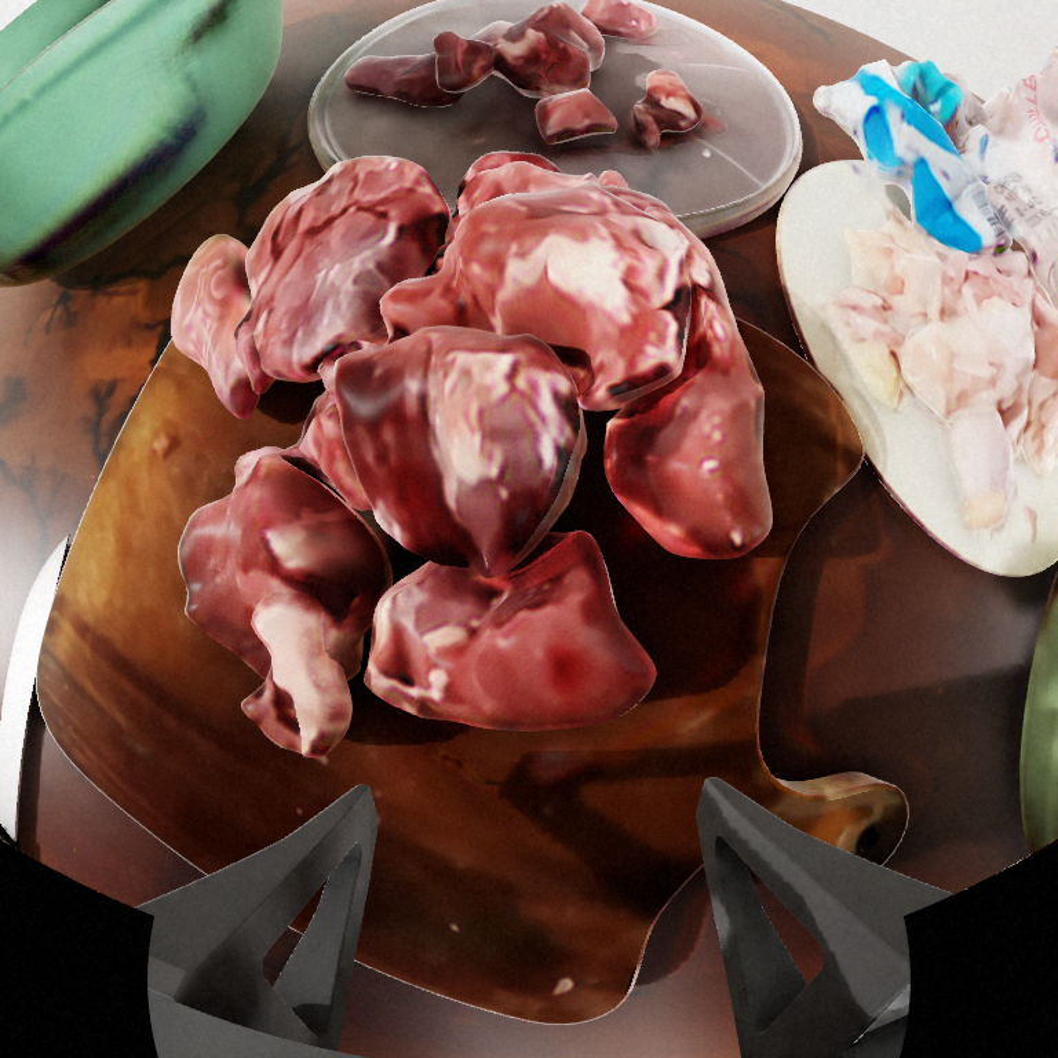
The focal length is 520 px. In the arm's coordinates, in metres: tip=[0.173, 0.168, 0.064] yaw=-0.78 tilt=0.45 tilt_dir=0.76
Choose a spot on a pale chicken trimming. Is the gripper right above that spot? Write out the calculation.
Pale chicken trimming: pixel (978, 473)
Where the gripper would land: (533, 775)
Gap right in the picture ≈ 0.188 m
Gap up in the picture ≈ 0.096 m
Picture right, in the arm's axes = (cos(yaw), sin(yaw)) = (cos(-0.78), sin(-0.78)) = (0.711, -0.703)
Picture up, in the arm's axes = (-sin(yaw), cos(yaw)) = (0.703, 0.711)
Move = gap right * picture right + gap up * picture up = 0.188 * (0.711, -0.703) + 0.096 * (0.703, 0.711) = (0.201, -0.064) m
Goal = tip + move = (0.173, 0.168) + (0.201, -0.064) = (0.374, 0.104) m
Length of the move = sqrt(0.201^2 + (-0.064)^2) = 0.211 m
Lined up (within 0.02 m)? 0.211 >= 0.02, so no
